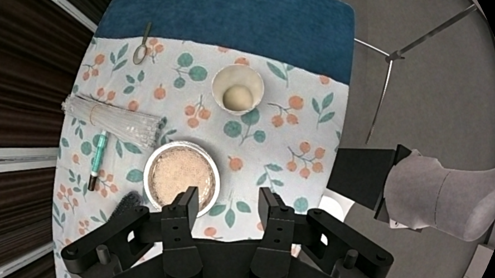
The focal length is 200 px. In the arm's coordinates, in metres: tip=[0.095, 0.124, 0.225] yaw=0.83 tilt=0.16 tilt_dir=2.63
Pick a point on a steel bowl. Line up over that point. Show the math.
Steel bowl: pixel (209, 201)
Where the gripper would land: (233, 169)
Gap right in the image ≈ -0.037 m
Gap up in the image ≈ -0.049 m
Image right, in the arm's axes = (cos(yaw), sin(yaw)) = (cos(0.83), sin(0.83)) = (0.675, 0.738)
Image up, in the arm's axes = (-sin(yaw), cos(yaw)) = (-0.738, 0.675)
Move = gap right × image right + gap up × image up = -0.037 × (0.675, 0.738) + (-0.049) × (-0.738, 0.675) = (0.011, -0.060) m
Target = tip + move = (0.095, 0.124) + (0.011, -0.060) = (0.106, 0.064) m
Length of the move = √(0.011² + (-0.060)²) = 0.061 m
Lined up before moving (within 0.02 m)? 0.061 ≥ 0.02, so no
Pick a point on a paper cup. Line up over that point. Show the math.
Paper cup: pixel (234, 79)
Where the gripper would land: (233, 169)
Gap right in the image ≈ 0.003 m
Gap up in the image ≈ 0.149 m
Image right, in the arm's axes = (cos(yaw), sin(yaw)) = (cos(0.83), sin(0.83)) = (0.675, 0.738)
Image up, in the arm's axes = (-sin(yaw), cos(yaw)) = (-0.738, 0.675)
Move = gap right × image right + gap up × image up = 0.003 × (0.675, 0.738) + 0.149 × (-0.738, 0.675) = (-0.108, 0.103) m
Target = tip + move = (0.095, 0.124) + (-0.108, 0.103) = (-0.013, 0.227) m
Length of the move = √((-0.108)² + 0.103²) = 0.149 m
Lined up before moving (within 0.02 m)? 0.149 ≥ 0.02, so no
